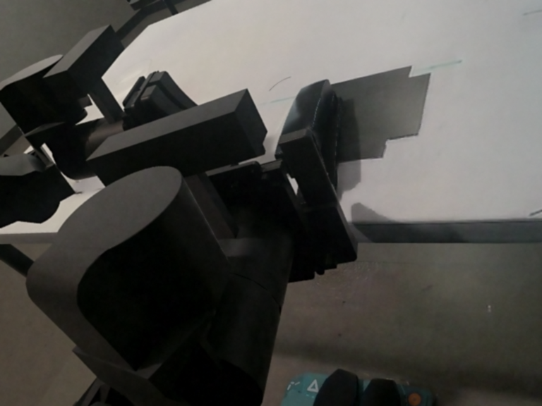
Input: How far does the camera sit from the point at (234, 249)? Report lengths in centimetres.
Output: 23.7
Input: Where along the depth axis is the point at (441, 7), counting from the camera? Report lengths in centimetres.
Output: 56.4
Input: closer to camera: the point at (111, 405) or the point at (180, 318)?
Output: point at (180, 318)
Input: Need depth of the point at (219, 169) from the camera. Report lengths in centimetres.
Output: 27.0
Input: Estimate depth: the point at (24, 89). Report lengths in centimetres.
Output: 39.2
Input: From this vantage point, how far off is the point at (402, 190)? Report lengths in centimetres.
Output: 37.2
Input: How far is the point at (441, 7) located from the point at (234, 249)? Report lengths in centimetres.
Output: 49.3
